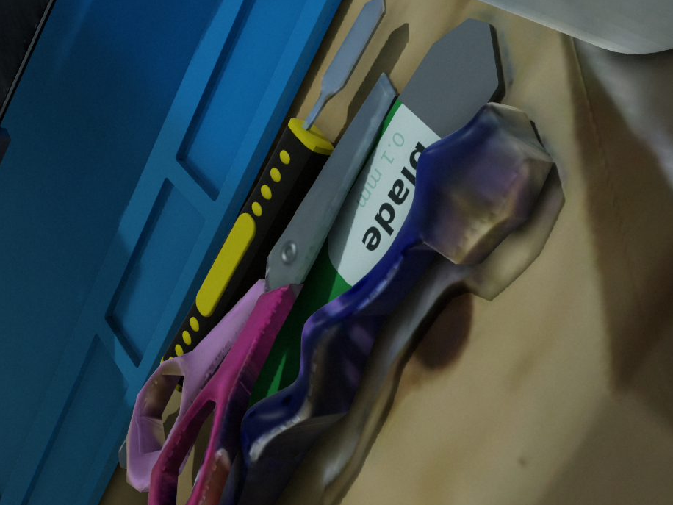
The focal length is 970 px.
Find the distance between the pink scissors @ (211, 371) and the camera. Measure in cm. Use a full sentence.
From the lens, the pink scissors @ (211, 371) are about 26.0 centimetres away.

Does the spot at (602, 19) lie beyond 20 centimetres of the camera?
Nope

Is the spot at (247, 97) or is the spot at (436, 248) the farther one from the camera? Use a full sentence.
Between the spot at (247, 97) and the spot at (436, 248), the one lying at greater depth is the spot at (247, 97).

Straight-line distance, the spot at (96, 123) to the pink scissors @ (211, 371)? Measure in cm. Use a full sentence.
A string stretched from the spot at (96, 123) to the pink scissors @ (211, 371) would measure 13.0 centimetres.

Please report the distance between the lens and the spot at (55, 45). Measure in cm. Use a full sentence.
The distance between the lens and the spot at (55, 45) is 38.1 centimetres.

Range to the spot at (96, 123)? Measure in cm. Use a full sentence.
The spot at (96, 123) lies at roughly 35.0 centimetres from the camera.

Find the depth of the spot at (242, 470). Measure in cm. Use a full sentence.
Judging by eye, the spot at (242, 470) is 24.2 centimetres from the camera.

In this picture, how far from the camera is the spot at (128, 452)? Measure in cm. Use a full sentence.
From the viewpoint of this photo, the spot at (128, 452) is 27.5 centimetres away.

